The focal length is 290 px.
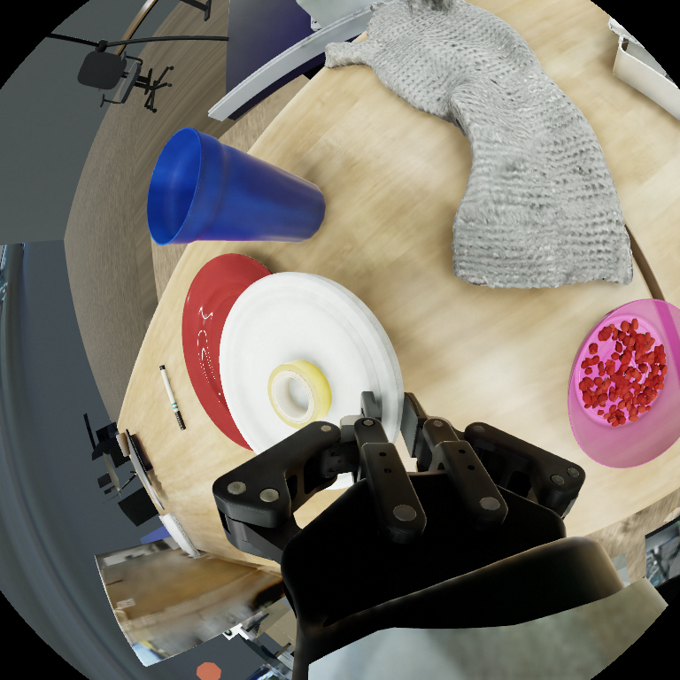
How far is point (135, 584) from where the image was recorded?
1.534 ft

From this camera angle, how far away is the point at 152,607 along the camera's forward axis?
1.086 feet

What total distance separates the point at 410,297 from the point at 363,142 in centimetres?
15.7

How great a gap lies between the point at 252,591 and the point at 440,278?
76.9cm

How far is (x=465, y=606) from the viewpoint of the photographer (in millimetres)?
23

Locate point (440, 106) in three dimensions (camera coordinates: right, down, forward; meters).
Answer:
(0.084, -0.195, 0.178)

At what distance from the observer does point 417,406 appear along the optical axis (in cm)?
14.1

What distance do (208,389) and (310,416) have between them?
0.291 meters

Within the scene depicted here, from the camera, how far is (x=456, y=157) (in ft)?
0.637

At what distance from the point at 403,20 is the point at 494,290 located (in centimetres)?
29.8

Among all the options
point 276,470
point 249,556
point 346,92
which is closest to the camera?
point 276,470

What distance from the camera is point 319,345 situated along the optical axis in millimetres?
185

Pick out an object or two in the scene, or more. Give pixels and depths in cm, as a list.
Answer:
- blue cup [196,163]: 19.1 cm
- grey knitted cloth [461,77]: 15.4 cm

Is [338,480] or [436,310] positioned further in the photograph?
[436,310]

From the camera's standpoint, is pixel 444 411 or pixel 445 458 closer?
pixel 445 458

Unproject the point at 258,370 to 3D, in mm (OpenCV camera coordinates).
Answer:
(-63, 24, 220)

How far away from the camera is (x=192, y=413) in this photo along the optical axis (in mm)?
489

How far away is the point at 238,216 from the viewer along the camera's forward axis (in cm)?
18.6
